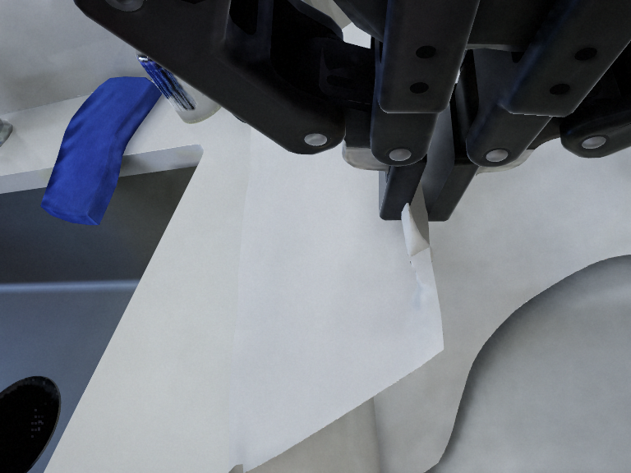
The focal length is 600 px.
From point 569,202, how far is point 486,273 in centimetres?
4.4

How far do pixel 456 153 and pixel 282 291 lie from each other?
0.251ft

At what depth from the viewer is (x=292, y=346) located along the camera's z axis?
17.3 cm

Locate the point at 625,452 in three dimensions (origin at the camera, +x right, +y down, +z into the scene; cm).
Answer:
(9.6, 6.7, 18.5)

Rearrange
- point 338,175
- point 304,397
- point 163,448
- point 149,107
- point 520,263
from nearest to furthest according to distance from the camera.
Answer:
point 304,397 < point 338,175 < point 520,263 < point 163,448 < point 149,107

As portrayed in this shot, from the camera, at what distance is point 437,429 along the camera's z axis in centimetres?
21.0

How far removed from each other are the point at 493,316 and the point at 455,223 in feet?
0.18

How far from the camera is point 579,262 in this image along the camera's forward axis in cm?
21.3

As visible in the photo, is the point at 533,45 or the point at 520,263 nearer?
the point at 533,45

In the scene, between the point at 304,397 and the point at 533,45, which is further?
the point at 304,397

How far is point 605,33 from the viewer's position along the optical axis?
8.5cm

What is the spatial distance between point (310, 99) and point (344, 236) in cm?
7.6

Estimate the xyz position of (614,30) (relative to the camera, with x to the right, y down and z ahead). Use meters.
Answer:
(0.042, -0.029, 0.085)

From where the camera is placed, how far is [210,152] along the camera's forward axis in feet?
1.28

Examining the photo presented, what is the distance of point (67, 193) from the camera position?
1.359 ft

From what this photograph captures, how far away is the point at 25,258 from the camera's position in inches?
24.95

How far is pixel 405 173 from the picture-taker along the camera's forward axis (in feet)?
0.46

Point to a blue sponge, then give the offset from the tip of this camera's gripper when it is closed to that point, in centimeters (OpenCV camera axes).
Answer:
(91,173), offset (-18.4, -3.0, 24.3)
